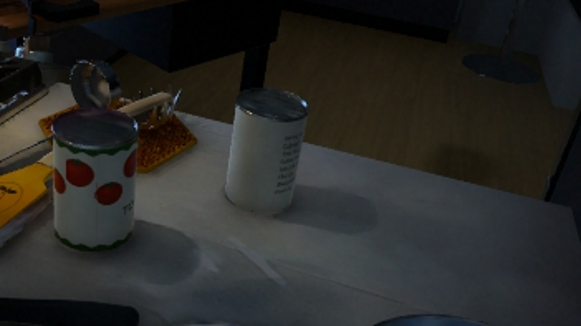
The image puts the spot at pixel <22, 258> at a depth of 573 mm.
The image puts the black handled utensil at <72, 315> at a depth of 499 mm.
The image puts the metal ladle at <93, 86> at a depth of 829 mm.
The image puts the yellow spatula at <12, 191> at a depth of 633 mm.
The image puts the spot at pixel <60, 302> at a depth of 505 mm.
The image puts the spot at pixel <467, 214> at a depth of 763 mm.
Judging by eye, the spot at pixel <153, 105> is 796 mm from the camera.
